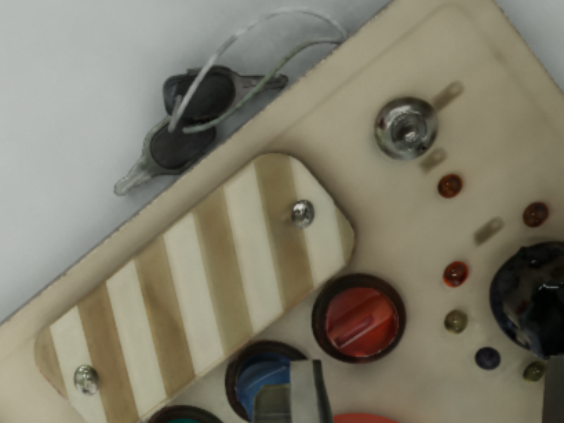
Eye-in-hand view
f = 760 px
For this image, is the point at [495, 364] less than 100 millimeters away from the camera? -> no
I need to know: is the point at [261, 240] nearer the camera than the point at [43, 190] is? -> yes
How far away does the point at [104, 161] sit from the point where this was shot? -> about 210 millimeters
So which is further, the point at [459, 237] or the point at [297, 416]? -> the point at [459, 237]
